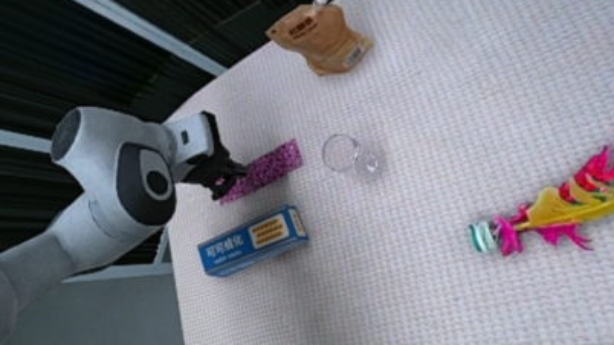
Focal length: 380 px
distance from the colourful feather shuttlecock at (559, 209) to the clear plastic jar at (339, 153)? 11 inches
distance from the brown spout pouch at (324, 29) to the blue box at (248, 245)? 15 inches
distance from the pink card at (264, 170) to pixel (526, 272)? 17 inches
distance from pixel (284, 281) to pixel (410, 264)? 9 inches
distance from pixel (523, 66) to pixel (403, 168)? 8 inches
